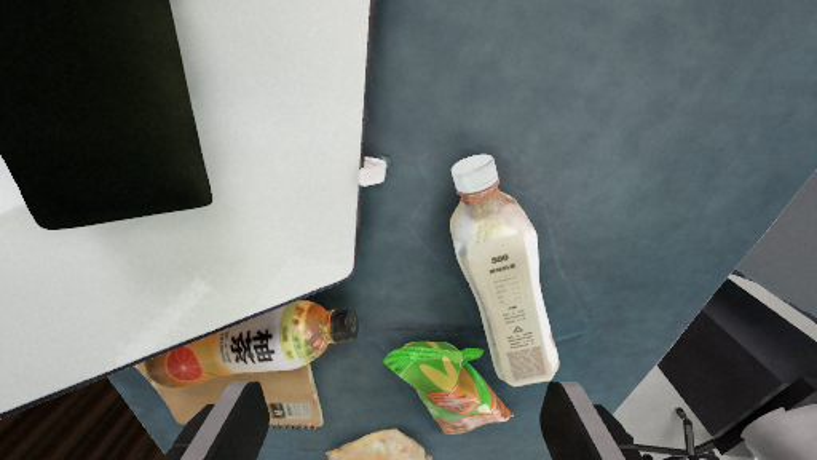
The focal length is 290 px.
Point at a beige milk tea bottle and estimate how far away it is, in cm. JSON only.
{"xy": [517, 342], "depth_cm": 25.1}
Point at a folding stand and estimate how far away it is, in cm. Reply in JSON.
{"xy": [372, 176], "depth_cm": 20.3}
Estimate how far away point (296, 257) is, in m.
0.206
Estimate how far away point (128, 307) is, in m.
0.152
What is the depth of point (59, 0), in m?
0.077
